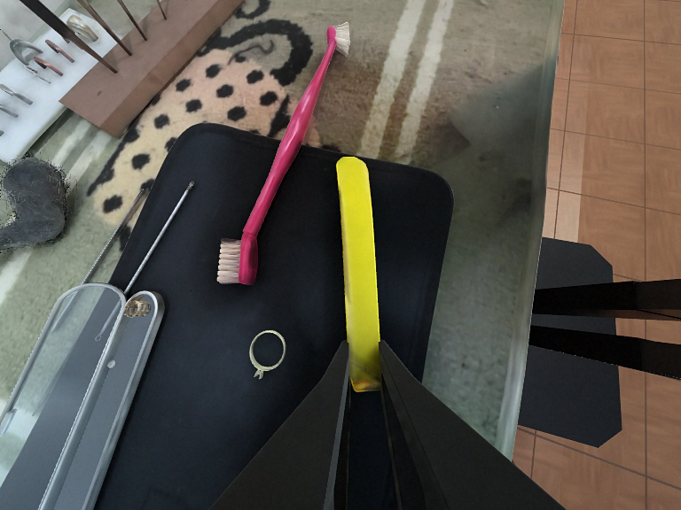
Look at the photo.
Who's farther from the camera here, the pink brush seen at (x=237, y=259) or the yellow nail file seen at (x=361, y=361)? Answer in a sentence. As for the pink brush seen at (x=237, y=259) and the yellow nail file seen at (x=361, y=361), the farther away is the pink brush.
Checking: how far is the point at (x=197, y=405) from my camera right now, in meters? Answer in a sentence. The point at (x=197, y=405) appears at a camera distance of 0.122 metres.
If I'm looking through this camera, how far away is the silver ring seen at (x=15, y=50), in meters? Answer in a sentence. Relative to the camera, the silver ring seen at (x=15, y=50) sits at a depth of 0.189 metres.
